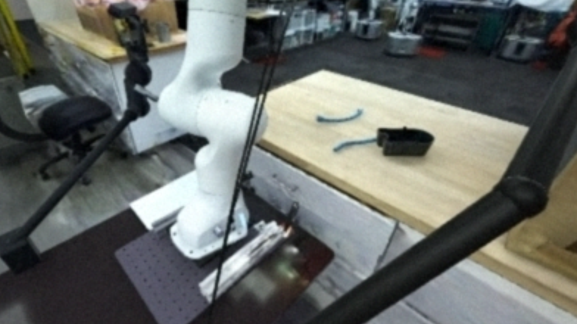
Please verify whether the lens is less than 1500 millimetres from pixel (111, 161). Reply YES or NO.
NO.
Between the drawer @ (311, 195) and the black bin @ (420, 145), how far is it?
About 388 millimetres.
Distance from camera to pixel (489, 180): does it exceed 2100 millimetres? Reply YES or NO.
NO.
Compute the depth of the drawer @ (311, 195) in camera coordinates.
About 974 millimetres.
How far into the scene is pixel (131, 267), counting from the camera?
About 705 millimetres.
